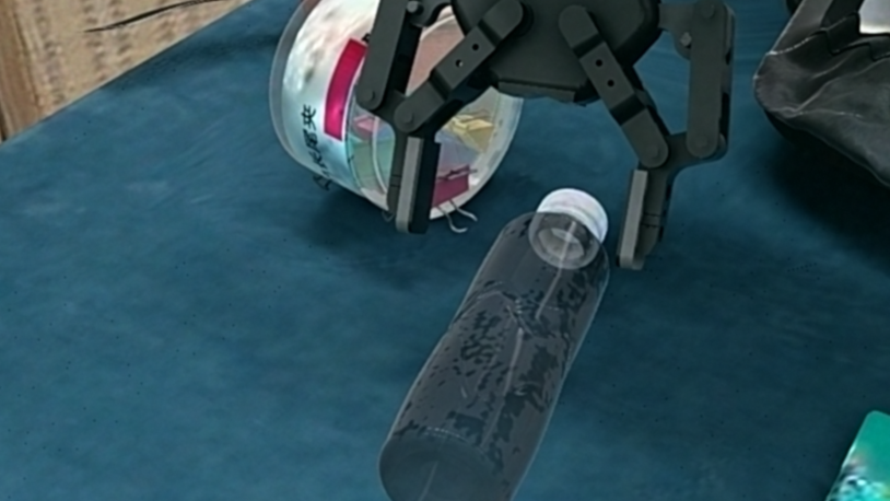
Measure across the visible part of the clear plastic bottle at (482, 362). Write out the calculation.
True span ≈ 5.1 cm
Edge pixels: (439, 341), (556, 400)
Apparent span = √((556 − 439)² + (400 − 341)²) = 131 px
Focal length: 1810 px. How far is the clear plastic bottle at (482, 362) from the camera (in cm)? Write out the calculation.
Distance = focal length × true span ÷ apparent span = 1810 × 5.1 ÷ 131 = 70.5 cm
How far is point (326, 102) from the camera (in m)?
0.81
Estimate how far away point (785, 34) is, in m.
0.87
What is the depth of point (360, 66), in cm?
79.2
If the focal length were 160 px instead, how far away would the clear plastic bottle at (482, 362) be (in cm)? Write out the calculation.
Distance = focal length × true span ÷ apparent span = 160 × 5.1 ÷ 131 = 6.2 cm
